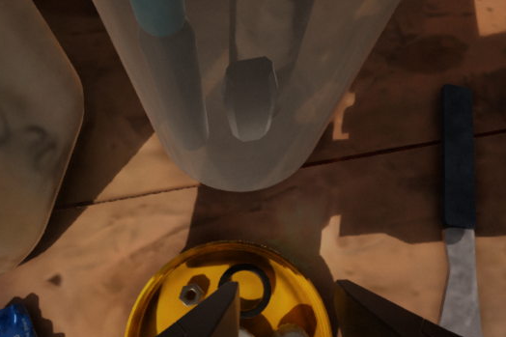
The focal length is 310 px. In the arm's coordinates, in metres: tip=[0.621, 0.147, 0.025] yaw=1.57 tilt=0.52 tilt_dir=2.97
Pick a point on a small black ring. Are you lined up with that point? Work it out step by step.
Small black ring: pixel (267, 293)
Going straight down, the gripper lands at: (271, 293)
Offset right in the image ≈ -0.002 m
Offset up in the image ≈ 0.000 m
Image right, in the arm's axes = (cos(yaw), sin(yaw)) = (cos(1.57), sin(1.57)) = (0.001, 1.000)
Image up, in the arm's axes = (-sin(yaw), cos(yaw)) = (-1.000, 0.001)
Move = offset right × image right + offset up × image up = -0.002 × (0.001, 1.000) + 0.000 × (-1.000, 0.001) = (0.000, -0.002) m
New position = tip + move = (0.621, 0.147) + (0.000, -0.002) = (0.621, 0.145) m
Length of the move = √(0.000² + (-0.002)²) = 0.002 m
Lined up (within 0.02 m)? 0.002 < 0.02, so yes
